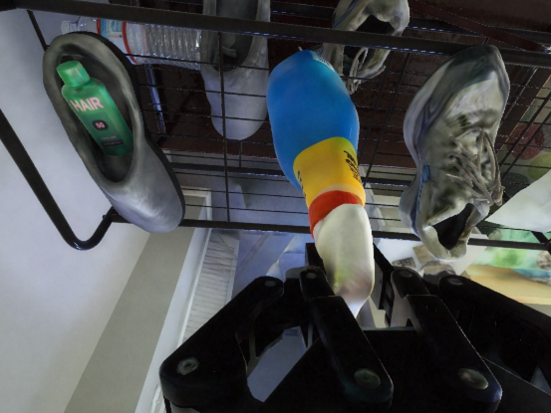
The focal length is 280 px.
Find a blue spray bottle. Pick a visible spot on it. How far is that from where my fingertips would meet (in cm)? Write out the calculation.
Where the fingertips would meet: at (338, 257), depth ≈ 16.8 cm
Blue spray bottle: at (323, 157), depth ≈ 19.9 cm
Ahead = object depth - fingertip depth = 19.9 - 16.8 = 3.1 cm
Right of the fingertips ≈ -0.4 cm
Down from the fingertips ≈ -6.8 cm
Total distance = sqrt(ahead^2 + right^2 + down^2) = sqrt(3.1^2 + (-0.4)^2 + (-6.8)^2) = 7.5 cm
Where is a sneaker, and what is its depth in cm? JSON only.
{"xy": [479, 79], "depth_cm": 28.0}
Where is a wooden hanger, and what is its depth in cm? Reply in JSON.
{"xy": [513, 42], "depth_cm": 36.8}
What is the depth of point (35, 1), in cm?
26.9
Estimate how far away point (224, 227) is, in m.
0.479
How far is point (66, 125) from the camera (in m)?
0.312
